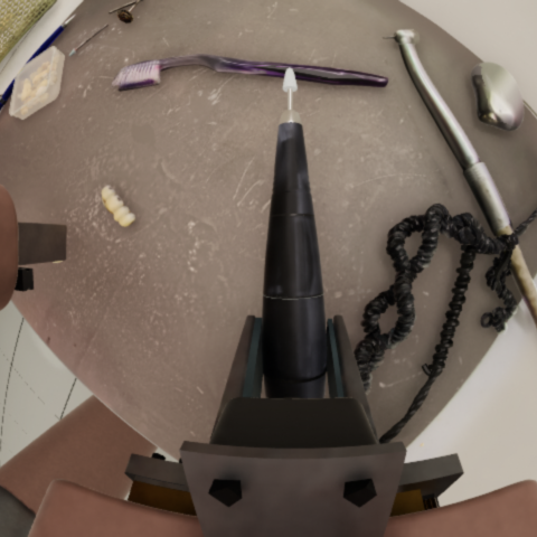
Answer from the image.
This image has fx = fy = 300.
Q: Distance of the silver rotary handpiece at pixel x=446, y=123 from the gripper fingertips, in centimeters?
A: 16.1
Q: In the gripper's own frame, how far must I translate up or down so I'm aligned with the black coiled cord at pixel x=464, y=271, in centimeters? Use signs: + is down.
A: -1.1
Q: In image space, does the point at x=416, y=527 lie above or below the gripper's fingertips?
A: below
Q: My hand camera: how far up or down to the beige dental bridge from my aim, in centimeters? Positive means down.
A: -3.8
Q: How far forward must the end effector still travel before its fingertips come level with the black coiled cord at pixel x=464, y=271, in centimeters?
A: 3.9
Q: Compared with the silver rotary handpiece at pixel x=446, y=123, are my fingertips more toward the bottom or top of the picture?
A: bottom
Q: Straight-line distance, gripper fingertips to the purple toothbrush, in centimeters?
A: 19.9
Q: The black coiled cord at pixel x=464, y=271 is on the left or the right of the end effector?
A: right
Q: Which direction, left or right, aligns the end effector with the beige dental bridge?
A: left
